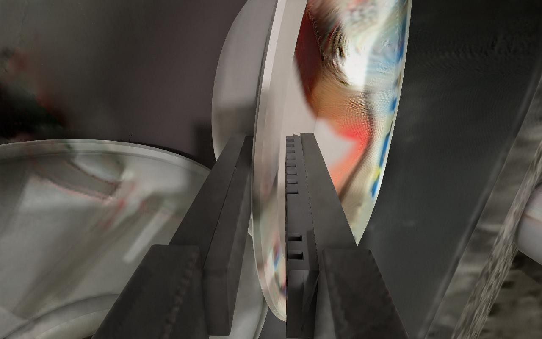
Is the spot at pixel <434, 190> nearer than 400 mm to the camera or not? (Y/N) Y
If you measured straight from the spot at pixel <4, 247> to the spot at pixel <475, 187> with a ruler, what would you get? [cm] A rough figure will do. Approximately 22 cm.
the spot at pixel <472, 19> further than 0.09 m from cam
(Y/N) Y
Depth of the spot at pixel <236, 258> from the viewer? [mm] I'd estimate 53 mm.
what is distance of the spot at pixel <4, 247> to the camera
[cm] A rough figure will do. Depth: 11 cm.
